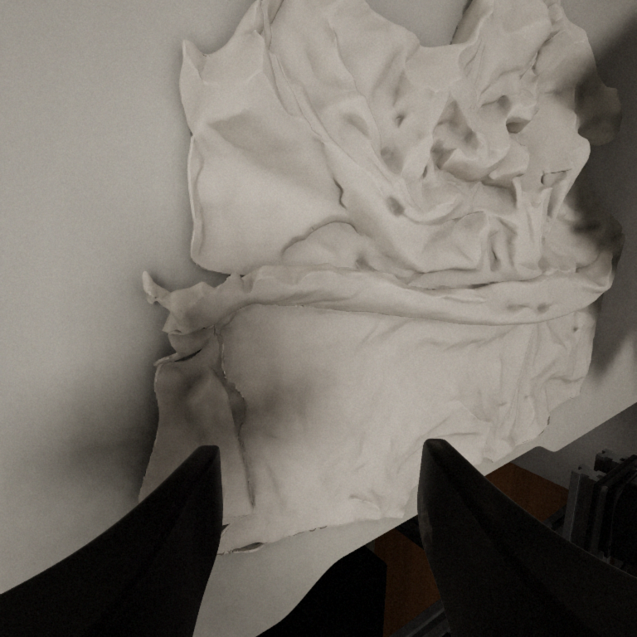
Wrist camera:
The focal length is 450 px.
Question: How much do the fingers need to go left or right to get in line with the white cloth near (344, 314) in centimeters?
Answer: 1.9 centimetres right, approximately.

Question: Sideways and up-down adjustment to point the claw at the spot at pixel (212, 12) in centimeters?
Answer: Shift 5.2 centimetres left and 15.1 centimetres up.

Question: Should the TCP slide left or right to align with the spot at pixel (89, 415)?
Answer: My answer: left.

Question: How much lateral travel brings the tool tip in line with the spot at pixel (166, 360) in centimeters?
Answer: For the spot at pixel (166, 360): 7.8 centimetres left.

Question: Estimate the distance between the camera and the spot at pixel (89, 415). Give it in centimeters.
Answer: Somewhere near 22.7 centimetres.

Question: The white cloth near (344, 314): still ahead of the fingertips after they advance 33 centimetres in the direction they face? (yes/no)
Answer: No.

